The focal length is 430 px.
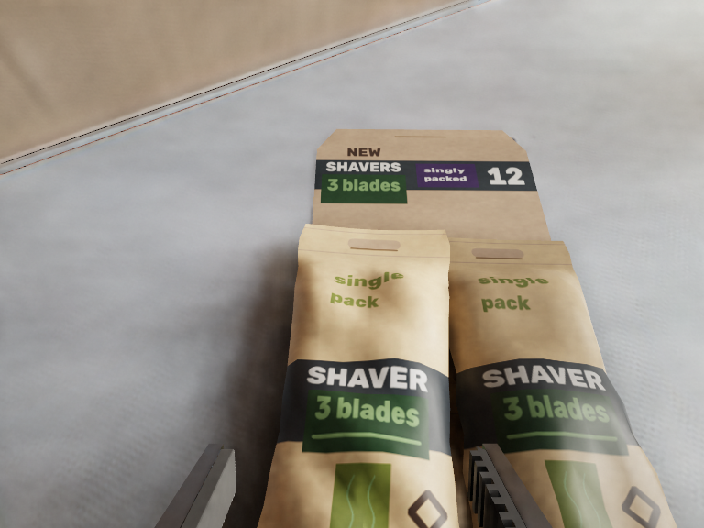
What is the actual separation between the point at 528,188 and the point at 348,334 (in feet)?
0.429

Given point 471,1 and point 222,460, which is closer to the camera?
point 222,460

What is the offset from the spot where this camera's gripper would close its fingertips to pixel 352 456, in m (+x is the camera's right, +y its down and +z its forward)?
(0.000, 0.007, 0.022)

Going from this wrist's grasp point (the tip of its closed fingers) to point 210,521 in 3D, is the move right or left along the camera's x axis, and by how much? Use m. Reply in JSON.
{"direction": "left", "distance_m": 0.029}

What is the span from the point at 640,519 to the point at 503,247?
109mm

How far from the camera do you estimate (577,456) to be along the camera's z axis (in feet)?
0.422

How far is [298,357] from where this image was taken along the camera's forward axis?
0.489ft

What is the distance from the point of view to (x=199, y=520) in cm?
8.1

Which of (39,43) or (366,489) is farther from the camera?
(39,43)

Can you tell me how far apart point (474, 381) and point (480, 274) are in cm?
4.7

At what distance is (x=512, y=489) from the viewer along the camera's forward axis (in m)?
0.089

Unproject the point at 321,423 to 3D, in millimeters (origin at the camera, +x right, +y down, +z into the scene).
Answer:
(-10, 50, 134)

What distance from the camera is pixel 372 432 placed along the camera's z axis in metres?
0.128

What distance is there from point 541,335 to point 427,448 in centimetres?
6.1

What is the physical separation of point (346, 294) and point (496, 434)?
0.230 ft

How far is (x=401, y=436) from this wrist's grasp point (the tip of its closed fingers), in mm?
29

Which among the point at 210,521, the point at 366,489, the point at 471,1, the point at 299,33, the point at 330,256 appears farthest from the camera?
the point at 471,1

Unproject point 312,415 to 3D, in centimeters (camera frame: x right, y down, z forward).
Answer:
(-1.3, 4.8, 13.7)

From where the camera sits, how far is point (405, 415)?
135 millimetres

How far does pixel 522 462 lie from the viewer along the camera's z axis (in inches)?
5.07

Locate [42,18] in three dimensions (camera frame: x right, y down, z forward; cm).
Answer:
(-13.2, -10.4, 18.2)

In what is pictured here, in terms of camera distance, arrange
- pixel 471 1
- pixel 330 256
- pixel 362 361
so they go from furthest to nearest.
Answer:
pixel 471 1 → pixel 330 256 → pixel 362 361

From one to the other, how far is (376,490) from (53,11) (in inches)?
8.92

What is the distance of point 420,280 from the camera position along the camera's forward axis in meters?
0.164

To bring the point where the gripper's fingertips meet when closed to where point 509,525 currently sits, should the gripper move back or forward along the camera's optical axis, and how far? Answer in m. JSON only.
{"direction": "back", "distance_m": 0.025}

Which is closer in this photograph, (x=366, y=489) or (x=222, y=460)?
(x=222, y=460)

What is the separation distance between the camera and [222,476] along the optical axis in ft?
0.309
